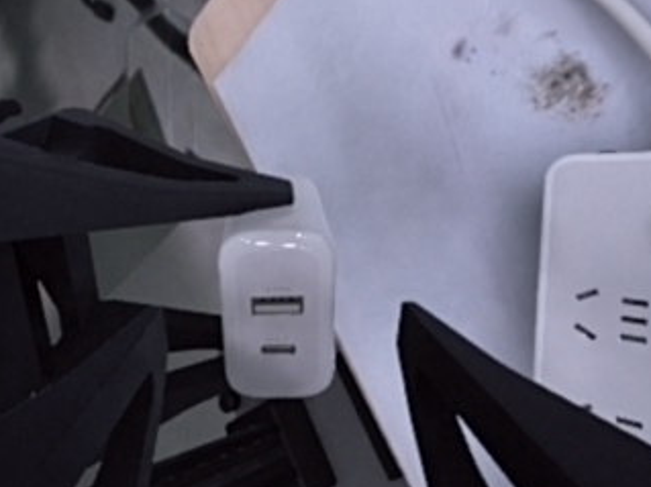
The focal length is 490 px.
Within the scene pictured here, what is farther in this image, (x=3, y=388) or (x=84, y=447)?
(x=3, y=388)

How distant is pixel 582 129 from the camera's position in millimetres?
229

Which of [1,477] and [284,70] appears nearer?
[1,477]

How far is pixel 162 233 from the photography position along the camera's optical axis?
1427mm

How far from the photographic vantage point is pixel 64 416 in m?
0.07

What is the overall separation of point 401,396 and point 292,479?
1.881ft

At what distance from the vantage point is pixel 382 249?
0.28 m

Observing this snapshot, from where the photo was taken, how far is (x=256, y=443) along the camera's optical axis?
76.9 centimetres

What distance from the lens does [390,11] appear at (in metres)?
0.28

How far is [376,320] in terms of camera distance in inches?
11.06

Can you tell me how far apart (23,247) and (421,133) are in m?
0.20

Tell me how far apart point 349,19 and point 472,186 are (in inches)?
5.08

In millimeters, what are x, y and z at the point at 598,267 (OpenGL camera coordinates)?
(98, -8, -199)

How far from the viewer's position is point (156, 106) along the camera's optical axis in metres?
1.33

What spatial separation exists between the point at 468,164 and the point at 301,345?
0.17 m

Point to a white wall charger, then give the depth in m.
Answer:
(260, 245), 0.112 m

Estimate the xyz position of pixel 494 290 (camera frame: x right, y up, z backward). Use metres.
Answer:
(0.077, -0.021, -0.248)
